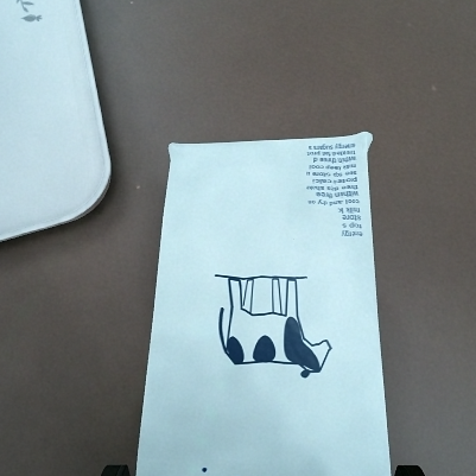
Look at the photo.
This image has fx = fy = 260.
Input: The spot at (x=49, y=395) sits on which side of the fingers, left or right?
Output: Confirmed: left.
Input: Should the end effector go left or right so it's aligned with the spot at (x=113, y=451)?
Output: It's left for the spot at (x=113, y=451).
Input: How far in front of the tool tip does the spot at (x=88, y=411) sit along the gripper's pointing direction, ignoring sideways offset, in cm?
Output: The spot at (x=88, y=411): 3.5 centimeters.
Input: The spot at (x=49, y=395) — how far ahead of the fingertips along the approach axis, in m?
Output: I'd say 0.040 meters.
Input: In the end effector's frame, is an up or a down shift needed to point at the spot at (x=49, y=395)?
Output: In the tool frame, the vertical direction toward the spot at (x=49, y=395) is down.
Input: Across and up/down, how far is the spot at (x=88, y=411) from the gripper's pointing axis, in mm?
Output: Shift 90 millimeters to the left and 28 millimeters down.
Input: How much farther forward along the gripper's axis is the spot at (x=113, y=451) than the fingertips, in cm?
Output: About 2.4 centimeters along the axis.
